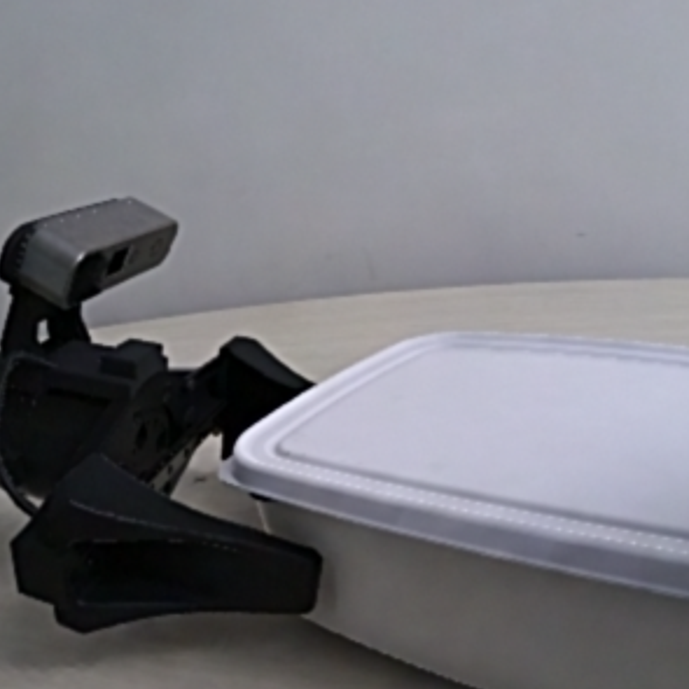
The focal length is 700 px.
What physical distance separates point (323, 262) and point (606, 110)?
311mm

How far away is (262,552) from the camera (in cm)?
19.1

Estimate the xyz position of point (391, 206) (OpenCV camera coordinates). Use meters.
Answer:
(0.044, -0.133, 0.664)

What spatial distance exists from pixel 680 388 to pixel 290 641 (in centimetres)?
15.1

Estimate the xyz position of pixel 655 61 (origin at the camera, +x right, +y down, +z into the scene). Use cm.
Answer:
(26.2, -25.3, 53.5)

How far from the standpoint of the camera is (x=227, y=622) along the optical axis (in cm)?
22.8

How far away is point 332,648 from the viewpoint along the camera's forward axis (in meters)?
0.206

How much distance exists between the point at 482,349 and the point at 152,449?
13.5 cm

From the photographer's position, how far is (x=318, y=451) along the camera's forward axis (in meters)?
0.206

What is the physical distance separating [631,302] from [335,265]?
297mm

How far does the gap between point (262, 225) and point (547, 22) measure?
34.4 cm

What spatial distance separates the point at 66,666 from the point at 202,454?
0.174 metres

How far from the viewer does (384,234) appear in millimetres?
675

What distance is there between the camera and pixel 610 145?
0.573 m

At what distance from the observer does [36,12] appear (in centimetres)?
72.0

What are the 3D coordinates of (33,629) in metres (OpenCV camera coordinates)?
(-0.124, 0.108, 0.240)

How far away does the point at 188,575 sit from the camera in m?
0.199

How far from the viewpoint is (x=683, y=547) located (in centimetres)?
12.8

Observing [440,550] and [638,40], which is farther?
[638,40]
